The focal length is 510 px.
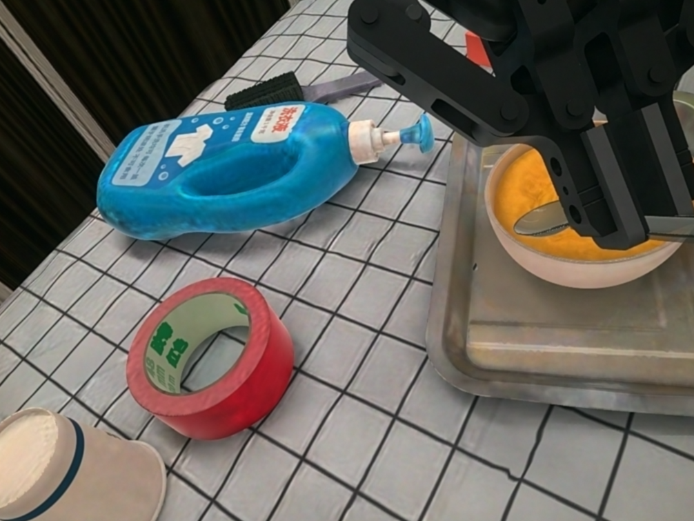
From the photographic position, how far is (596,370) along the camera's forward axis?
0.28 m

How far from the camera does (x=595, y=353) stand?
290 millimetres

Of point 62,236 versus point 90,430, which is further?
point 62,236

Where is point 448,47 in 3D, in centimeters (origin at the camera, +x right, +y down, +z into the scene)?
(2.9, -6.0, 14.4)

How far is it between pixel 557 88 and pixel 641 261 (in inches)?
6.09

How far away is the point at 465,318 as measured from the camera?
1.067 ft

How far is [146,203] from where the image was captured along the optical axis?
0.41 metres

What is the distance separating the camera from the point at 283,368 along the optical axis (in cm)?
32.9

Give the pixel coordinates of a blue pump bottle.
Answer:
(270, 185)

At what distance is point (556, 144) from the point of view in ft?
0.50

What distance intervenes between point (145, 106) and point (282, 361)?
35.75 inches

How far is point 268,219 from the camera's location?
15.76 inches

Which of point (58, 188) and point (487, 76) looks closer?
point (487, 76)

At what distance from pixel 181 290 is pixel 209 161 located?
0.394ft

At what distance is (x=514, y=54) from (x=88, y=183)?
40.48 inches

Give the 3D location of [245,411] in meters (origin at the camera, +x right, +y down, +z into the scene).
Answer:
(-0.061, 0.092, 0.312)

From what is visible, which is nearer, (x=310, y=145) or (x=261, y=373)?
(x=261, y=373)

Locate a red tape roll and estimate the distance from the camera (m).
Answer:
[148, 380], 0.316 m

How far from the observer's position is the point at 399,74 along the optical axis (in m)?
0.16
